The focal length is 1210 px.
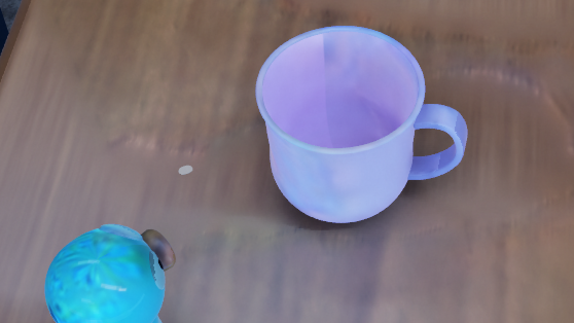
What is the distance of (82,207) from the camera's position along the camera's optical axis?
1.342 ft

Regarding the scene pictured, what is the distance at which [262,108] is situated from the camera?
368mm

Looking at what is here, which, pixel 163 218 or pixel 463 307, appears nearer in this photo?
pixel 463 307

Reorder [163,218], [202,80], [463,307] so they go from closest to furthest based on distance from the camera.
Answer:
[463,307] → [163,218] → [202,80]

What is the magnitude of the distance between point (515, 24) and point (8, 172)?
0.631 ft

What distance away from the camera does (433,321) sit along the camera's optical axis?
0.376 meters

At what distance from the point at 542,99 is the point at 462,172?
4.4cm

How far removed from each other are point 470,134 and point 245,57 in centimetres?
8.9

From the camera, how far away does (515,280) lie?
0.384 m

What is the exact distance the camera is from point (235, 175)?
0.414 metres

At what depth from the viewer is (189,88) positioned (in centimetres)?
43.9

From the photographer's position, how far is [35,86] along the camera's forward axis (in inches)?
17.42

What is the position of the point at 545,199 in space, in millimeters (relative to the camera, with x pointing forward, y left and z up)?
(402, -87, -13)

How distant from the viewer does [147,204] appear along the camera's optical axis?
409mm

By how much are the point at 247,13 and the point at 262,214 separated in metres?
0.093

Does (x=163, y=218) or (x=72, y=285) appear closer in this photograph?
(x=72, y=285)

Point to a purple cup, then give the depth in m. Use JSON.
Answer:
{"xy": [312, 113], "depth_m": 0.415}

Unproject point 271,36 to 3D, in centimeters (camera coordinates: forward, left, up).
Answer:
(45.2, 0.6, 4.7)
